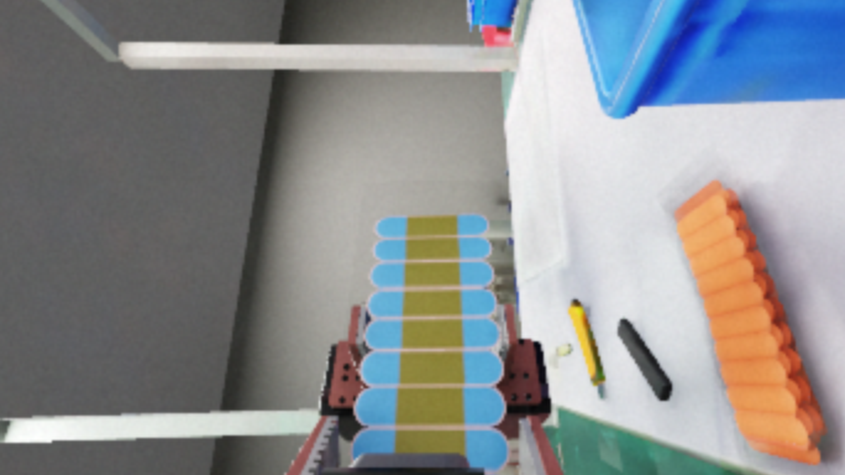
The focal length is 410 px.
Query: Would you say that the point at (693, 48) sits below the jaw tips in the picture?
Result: no
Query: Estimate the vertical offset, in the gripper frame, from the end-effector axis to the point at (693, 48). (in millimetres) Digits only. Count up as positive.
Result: +148
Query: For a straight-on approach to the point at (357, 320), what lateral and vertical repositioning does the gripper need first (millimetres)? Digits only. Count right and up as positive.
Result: (-35, +32)
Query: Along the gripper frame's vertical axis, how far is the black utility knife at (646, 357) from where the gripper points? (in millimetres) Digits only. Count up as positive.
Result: -99
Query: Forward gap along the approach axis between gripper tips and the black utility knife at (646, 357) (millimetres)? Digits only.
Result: 261
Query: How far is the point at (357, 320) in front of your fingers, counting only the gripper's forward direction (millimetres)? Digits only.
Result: 38
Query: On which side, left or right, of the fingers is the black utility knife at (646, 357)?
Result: right
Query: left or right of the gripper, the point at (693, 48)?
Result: right
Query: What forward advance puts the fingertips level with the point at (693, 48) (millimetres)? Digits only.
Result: 17
